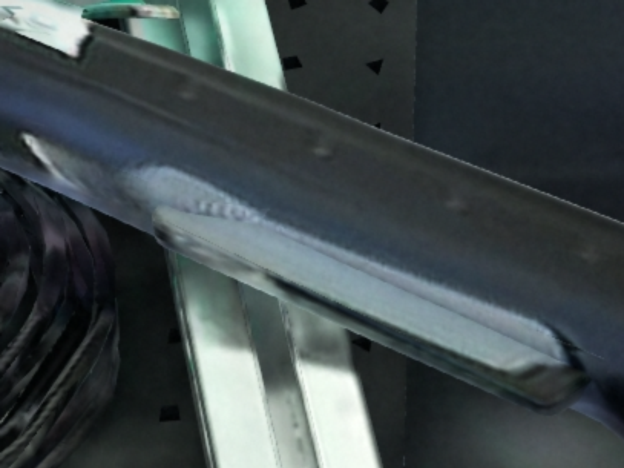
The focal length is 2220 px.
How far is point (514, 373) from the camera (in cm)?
54.0
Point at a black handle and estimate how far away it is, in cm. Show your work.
Pixel: (239, 151)
Edge pixels: (353, 331), (436, 150)
Size in the image = √((436 - 353)² + (331 - 150)²) = 199 px
True size ≈ 5.1 cm
Distance from the camera = focal length · true size / size in the image = 2220 · 5.1 / 199 = 56.9 cm
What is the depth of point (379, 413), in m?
0.588
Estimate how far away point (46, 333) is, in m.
0.567
